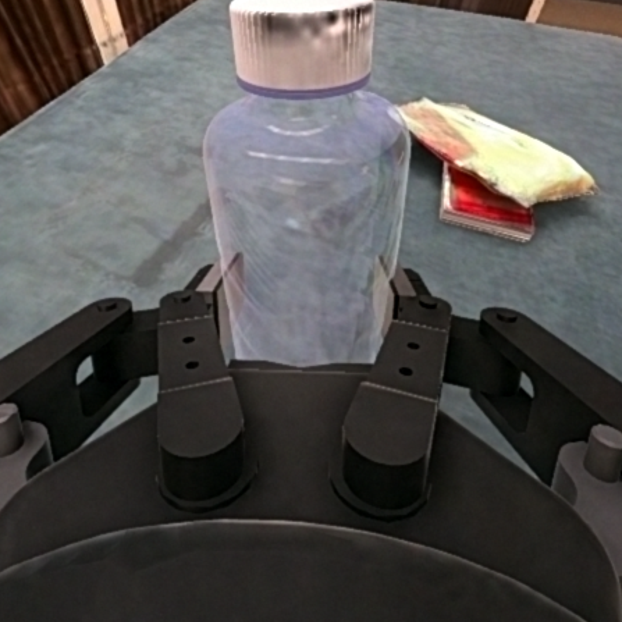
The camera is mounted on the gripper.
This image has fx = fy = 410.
what depth is the wrapped food bag located at x=498, y=150 at
I need it in centimeters.

around 33.2 centimeters

What is the depth value of the clear plastic water bottle located at x=323, y=234 (centimeters)?

around 9.0 centimeters

I'm trying to figure out if the spot at x=530, y=114 or the spot at x=525, y=263 is closer to the camera. Which?

the spot at x=525, y=263

hey which is further back, the spot at x=241, y=391 or the spot at x=20, y=88

the spot at x=20, y=88

depth of the spot at x=128, y=196
I need it in centimeters.

around 34.4 centimeters

Which of the spot at x=214, y=241 and the spot at x=223, y=34 is the camera farther from?

the spot at x=223, y=34

